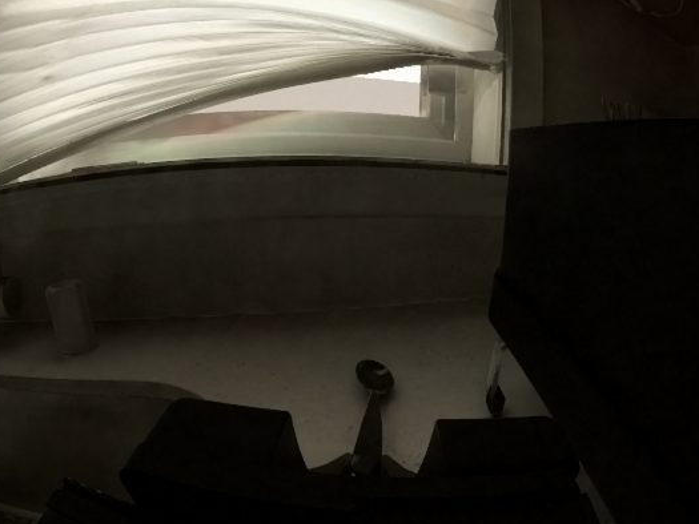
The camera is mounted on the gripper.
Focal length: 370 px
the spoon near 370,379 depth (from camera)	27.4 centimetres
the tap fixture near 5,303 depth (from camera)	25.5 centimetres
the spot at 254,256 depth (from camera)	38.1 centimetres
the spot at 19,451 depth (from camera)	25.0 centimetres
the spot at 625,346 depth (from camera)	10.1 centimetres
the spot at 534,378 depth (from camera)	16.6 centimetres
